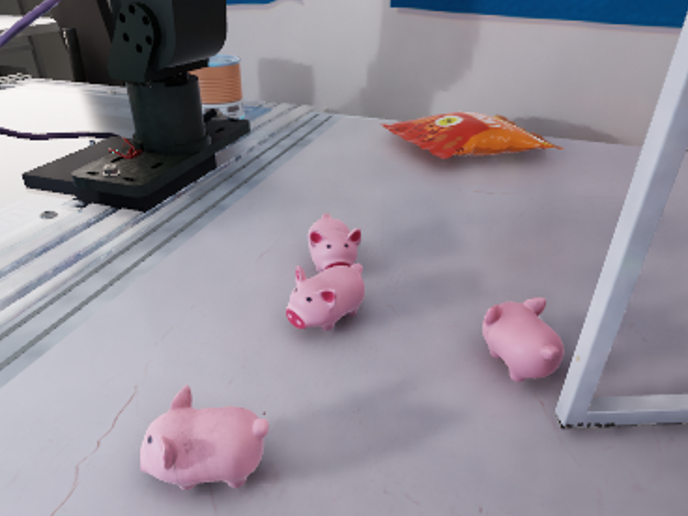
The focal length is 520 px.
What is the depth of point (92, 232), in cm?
39.5
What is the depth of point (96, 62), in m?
1.659
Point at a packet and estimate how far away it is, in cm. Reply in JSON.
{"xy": [487, 135], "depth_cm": 53.6}
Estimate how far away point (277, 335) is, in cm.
29.1
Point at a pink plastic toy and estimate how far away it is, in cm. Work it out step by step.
Location: (522, 335)
Edges: (507, 301), (537, 377)
Apparent size = √((537 − 507)² + (377 − 301)²) = 82 px
Actual size ≈ 4.2 cm
Distance = focal length × actual size ÷ apparent size = 520 × 4.2 ÷ 82 = 26.6 cm
